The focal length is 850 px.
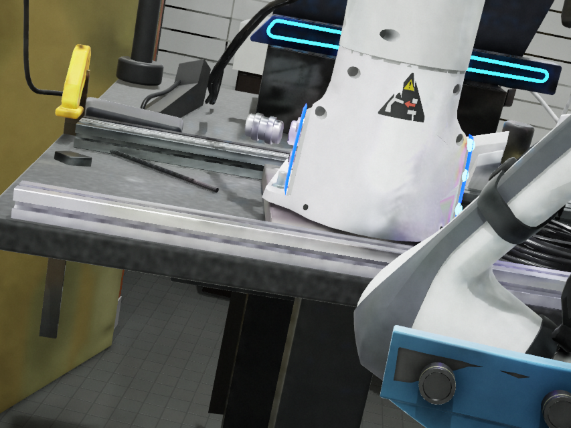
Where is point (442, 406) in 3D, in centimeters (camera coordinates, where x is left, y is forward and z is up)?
(-8.1, 43.8, -10.0)

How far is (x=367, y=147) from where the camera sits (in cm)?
68.7

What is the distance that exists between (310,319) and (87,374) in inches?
53.05

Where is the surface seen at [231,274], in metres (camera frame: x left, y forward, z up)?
(0.042, 0.653, -0.047)

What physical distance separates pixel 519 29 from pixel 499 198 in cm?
73.5

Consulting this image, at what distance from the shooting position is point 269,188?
2.440 ft

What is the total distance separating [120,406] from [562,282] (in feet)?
4.686

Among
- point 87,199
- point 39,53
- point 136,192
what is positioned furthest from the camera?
point 39,53

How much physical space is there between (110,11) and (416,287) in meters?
1.396

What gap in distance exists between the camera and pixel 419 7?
0.655 m

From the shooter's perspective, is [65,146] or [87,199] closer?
[87,199]

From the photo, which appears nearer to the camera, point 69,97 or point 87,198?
point 87,198

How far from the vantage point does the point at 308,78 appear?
3.780 feet

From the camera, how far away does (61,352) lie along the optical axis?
1953 millimetres

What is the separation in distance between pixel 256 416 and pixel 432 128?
0.999 meters

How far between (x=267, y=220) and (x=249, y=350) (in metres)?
0.831

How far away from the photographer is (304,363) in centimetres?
81.6

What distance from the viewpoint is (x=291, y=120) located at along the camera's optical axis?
1.170m

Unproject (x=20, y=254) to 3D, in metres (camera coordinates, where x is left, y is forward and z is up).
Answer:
(0.532, 1.697, -0.081)

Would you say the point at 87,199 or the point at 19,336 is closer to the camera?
the point at 87,199

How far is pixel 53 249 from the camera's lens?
0.640 metres

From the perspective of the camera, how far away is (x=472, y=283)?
20.40 inches

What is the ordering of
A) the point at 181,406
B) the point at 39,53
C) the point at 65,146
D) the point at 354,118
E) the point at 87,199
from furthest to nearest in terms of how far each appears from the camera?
the point at 181,406, the point at 39,53, the point at 65,146, the point at 354,118, the point at 87,199
